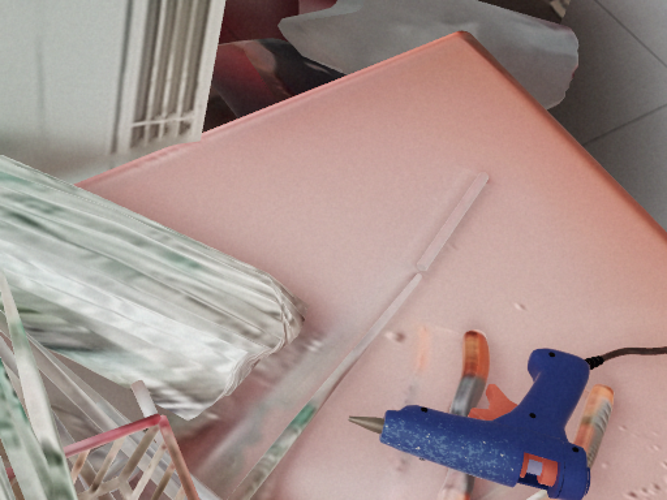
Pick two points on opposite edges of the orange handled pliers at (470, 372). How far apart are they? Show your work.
True span ≈ 1.5 cm
Edge pixels: (461, 371), (488, 376)
Apparent span = √((488 − 461)² + (376 − 371)²) = 27 px
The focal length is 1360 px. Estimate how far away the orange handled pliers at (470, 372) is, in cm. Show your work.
Depth = focal length × true span ÷ apparent span = 1360 × 1.5 ÷ 27 = 75.6 cm
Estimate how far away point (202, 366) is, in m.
0.689
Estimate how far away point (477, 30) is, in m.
1.178
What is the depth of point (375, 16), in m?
1.159
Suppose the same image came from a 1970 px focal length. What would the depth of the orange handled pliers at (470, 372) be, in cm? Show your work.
Depth = focal length × true span ÷ apparent span = 1970 × 1.5 ÷ 27 = 109.4 cm
